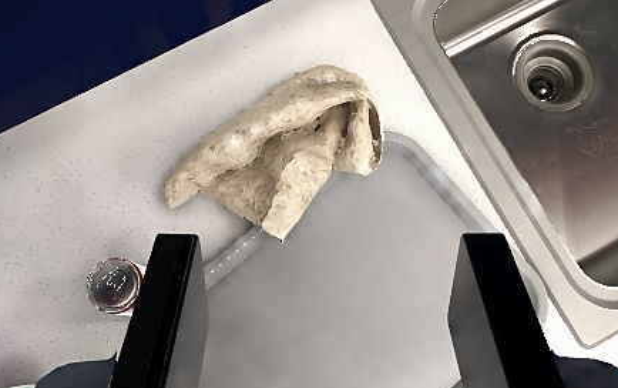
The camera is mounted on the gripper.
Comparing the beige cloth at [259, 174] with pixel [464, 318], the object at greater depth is the beige cloth at [259, 174].
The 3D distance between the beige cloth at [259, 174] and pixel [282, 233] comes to 8.2 cm.
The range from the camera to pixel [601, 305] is 75.3 cm.
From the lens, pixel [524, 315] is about 9.4 cm away.
